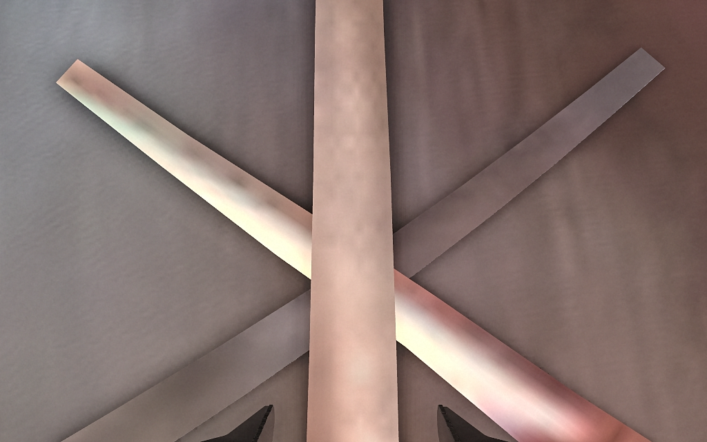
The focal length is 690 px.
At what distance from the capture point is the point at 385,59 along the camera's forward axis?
10.53 inches

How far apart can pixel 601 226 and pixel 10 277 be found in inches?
8.13

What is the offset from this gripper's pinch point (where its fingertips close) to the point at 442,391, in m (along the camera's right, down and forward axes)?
(0.028, 0.002, 0.033)

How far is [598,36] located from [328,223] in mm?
130

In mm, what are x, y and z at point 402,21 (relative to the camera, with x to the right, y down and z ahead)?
(19, -79, 273)

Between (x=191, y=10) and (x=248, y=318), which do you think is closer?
(x=248, y=318)

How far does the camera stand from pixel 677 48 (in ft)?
0.878

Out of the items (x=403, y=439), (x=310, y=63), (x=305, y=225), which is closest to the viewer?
(x=403, y=439)

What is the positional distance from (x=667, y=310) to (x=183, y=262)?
166 mm

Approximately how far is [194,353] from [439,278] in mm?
86

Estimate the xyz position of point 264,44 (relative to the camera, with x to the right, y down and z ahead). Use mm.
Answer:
(-35, -69, 270)

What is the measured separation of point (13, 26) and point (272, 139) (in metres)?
0.116

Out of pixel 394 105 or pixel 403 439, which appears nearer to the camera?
pixel 403 439

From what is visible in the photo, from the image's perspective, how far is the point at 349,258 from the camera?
0.235 metres

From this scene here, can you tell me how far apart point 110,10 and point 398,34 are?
0.377ft

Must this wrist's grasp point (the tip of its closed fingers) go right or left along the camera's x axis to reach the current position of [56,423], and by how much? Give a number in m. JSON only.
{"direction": "left", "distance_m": 0.096}

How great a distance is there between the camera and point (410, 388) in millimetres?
226

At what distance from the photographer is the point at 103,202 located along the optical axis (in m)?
0.249

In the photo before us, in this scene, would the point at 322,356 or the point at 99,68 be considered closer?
the point at 322,356

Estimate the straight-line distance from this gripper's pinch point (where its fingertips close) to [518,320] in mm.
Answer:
71

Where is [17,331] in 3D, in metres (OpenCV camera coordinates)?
(-0.113, 0.037, 0.234)

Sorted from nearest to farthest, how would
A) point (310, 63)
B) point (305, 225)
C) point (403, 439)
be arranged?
1. point (403, 439)
2. point (305, 225)
3. point (310, 63)

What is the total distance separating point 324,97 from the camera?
10.01 inches

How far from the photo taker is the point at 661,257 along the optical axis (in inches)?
9.44

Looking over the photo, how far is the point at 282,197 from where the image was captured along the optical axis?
0.244m

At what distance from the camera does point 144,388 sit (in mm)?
227
